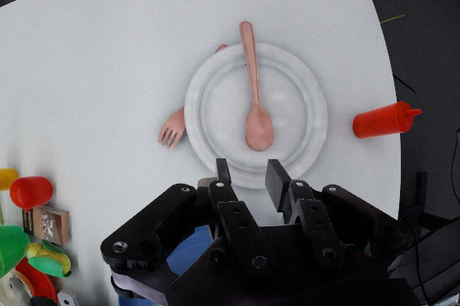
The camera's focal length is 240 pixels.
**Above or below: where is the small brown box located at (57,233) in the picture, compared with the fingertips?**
In the picture, the small brown box located at (57,233) is below the fingertips.

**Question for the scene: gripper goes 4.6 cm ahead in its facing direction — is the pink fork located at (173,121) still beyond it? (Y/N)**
Y

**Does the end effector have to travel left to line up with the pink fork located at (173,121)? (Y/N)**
Y

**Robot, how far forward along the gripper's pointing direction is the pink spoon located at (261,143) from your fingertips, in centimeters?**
The pink spoon located at (261,143) is 10.4 cm ahead.

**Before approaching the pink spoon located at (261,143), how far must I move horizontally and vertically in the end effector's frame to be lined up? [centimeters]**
Aligning the claw with the pink spoon located at (261,143) in the end effector's frame takes 3.6 cm right and 1.8 cm down.

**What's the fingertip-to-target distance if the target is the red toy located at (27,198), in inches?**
It measures 10.1 in.

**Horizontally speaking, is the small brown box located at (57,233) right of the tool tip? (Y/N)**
N

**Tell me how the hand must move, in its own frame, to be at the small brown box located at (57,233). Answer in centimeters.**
In the gripper's own frame, the offset from the fingertips to the small brown box located at (57,233) is 22.6 cm left, 13.1 cm down and 5.1 cm forward.

